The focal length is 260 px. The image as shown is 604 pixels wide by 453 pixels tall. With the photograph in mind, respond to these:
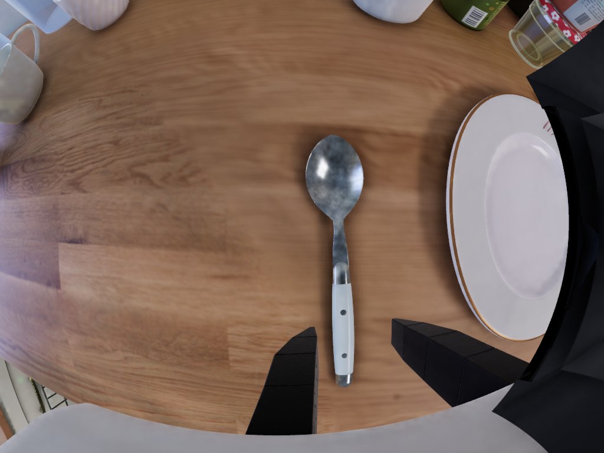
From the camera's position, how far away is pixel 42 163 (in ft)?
0.632

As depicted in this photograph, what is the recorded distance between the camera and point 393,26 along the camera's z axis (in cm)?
20.2

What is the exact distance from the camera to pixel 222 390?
18.9cm

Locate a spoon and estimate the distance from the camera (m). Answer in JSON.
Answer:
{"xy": [334, 184], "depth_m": 0.194}

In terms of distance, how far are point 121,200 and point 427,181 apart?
0.855 ft

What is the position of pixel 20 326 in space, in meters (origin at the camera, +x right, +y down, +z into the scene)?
(-0.369, 0.131, 0.185)

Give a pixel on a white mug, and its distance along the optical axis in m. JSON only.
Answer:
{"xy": [28, 108], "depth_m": 0.183}

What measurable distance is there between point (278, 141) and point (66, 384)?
0.368 meters

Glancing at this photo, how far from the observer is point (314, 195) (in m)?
0.189

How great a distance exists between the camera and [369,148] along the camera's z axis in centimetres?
19.7

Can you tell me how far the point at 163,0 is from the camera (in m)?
0.201

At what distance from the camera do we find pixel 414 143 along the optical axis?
198 millimetres

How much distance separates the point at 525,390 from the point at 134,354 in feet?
0.877

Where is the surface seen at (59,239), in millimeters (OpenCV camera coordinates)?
(-249, 14, 191)

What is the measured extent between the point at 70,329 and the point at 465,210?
1.278 ft

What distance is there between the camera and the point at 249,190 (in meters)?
0.195
